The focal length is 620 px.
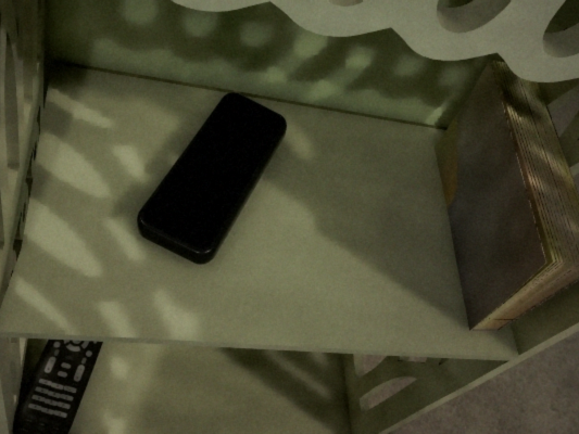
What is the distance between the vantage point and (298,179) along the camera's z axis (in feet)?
1.625

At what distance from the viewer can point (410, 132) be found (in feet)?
1.864

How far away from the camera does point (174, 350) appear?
2.335 feet

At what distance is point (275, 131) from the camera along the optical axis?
49.0cm

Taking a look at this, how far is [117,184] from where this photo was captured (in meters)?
0.438

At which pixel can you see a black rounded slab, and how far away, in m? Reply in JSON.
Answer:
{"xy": [186, 192], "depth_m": 0.433}

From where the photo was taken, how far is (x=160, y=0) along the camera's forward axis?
44.0 cm

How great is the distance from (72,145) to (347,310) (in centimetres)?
23.0

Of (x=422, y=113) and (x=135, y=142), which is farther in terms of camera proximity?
(x=422, y=113)

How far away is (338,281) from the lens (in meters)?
0.457

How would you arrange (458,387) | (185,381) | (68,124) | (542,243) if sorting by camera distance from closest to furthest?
(542,243)
(68,124)
(458,387)
(185,381)

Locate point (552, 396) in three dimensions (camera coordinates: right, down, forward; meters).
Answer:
(0.602, 0.412, 1.431)

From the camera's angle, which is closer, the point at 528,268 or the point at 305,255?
the point at 528,268

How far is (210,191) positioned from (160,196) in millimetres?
36

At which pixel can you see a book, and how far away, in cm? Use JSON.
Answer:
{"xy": [519, 257], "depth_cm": 41.7}

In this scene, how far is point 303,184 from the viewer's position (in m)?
0.494

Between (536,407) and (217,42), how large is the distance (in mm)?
1240

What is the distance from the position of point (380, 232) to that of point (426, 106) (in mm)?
141

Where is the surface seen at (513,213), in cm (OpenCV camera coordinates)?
(15.4, -0.3, 43.0)
